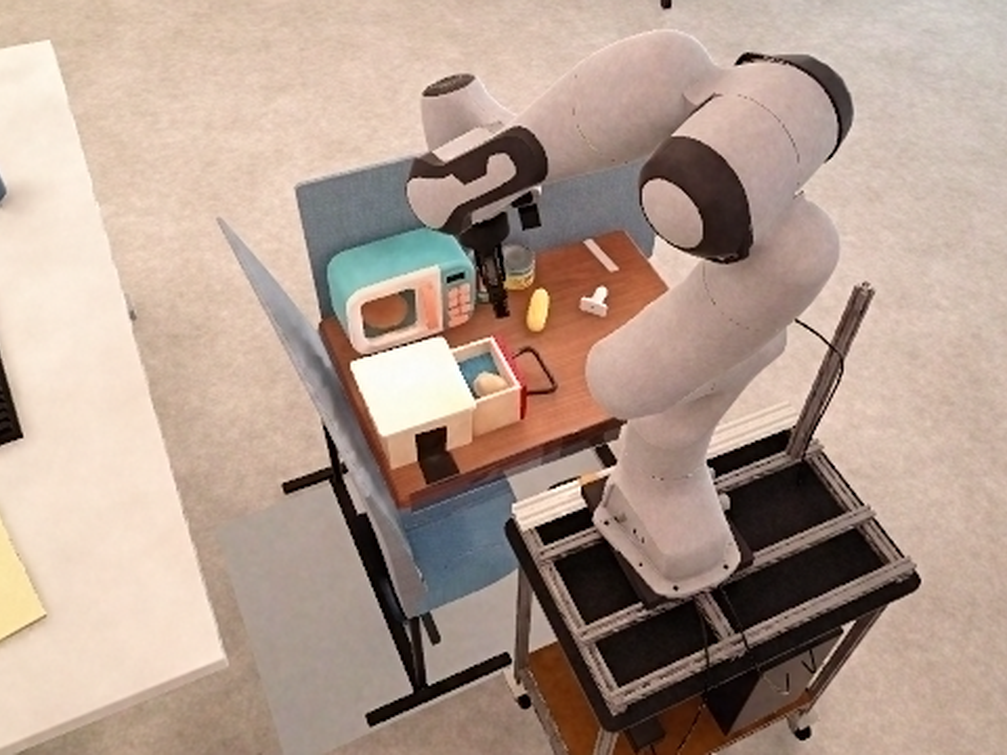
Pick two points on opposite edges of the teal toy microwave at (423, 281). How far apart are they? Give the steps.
True size ≈ 23.7 cm
Edges: (333, 309), (473, 266)
Size in pixels = √((473 - 333)² + (309 - 266)²) = 146 px
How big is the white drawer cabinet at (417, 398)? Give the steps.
True size ≈ 20.9 cm
Edges: (397, 348), (448, 476)
Size in pixels = √((448 - 397)² + (476 - 348)²) = 138 px
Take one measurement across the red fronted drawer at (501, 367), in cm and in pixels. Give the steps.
True size ≈ 13.8 cm
Edges: (491, 337), (519, 421)
Size in pixels = √((519 - 491)² + (421 - 337)²) = 89 px
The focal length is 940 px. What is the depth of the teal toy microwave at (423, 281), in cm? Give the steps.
Depth = focal length × true size / size in pixels = 940 × 23.7 / 146 = 152.6 cm
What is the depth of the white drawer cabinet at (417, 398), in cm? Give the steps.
Depth = focal length × true size / size in pixels = 940 × 20.9 / 138 = 142.4 cm
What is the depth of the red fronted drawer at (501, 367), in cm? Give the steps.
Depth = focal length × true size / size in pixels = 940 × 13.8 / 89 = 145.8 cm
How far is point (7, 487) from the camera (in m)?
1.296
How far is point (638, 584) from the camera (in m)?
1.269
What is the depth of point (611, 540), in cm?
130.8
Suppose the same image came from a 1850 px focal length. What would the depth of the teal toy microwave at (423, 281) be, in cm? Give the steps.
Depth = focal length × true size / size in pixels = 1850 × 23.7 / 146 = 300.3 cm
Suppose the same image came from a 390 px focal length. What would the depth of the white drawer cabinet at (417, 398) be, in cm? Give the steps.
Depth = focal length × true size / size in pixels = 390 × 20.9 / 138 = 59.1 cm
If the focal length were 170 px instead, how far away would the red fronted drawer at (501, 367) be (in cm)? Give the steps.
Depth = focal length × true size / size in pixels = 170 × 13.8 / 89 = 26.4 cm
